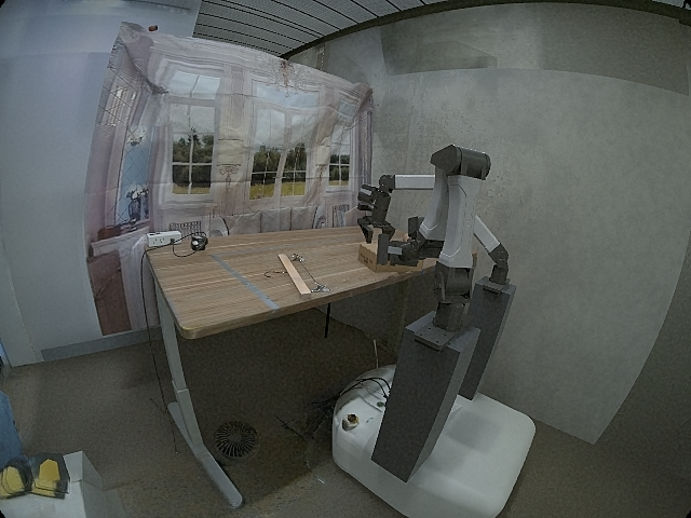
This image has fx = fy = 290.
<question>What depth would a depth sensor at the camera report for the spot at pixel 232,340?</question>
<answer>1.918 meters.</answer>
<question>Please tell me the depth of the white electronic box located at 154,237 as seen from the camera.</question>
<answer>0.975 meters.</answer>
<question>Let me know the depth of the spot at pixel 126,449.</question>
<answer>0.867 meters.</answer>
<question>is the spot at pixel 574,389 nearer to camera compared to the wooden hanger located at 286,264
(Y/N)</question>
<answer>N.</answer>
